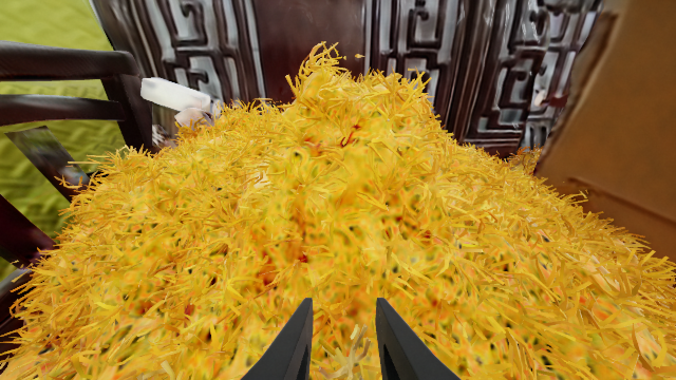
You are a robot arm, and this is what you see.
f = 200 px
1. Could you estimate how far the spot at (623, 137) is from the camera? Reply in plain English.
It's 21.7 centimetres away.
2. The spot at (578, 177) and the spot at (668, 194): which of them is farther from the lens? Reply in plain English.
I'd go with the spot at (578, 177).
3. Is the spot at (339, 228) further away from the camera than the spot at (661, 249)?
no
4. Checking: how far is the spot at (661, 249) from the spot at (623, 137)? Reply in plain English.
Straight line: 11.8 centimetres.
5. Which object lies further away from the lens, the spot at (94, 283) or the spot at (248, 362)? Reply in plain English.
The spot at (94, 283) is farther.
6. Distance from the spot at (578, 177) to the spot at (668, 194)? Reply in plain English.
They're about 7.0 centimetres apart.
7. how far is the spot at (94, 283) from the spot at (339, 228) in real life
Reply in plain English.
Around 19.0 centimetres.
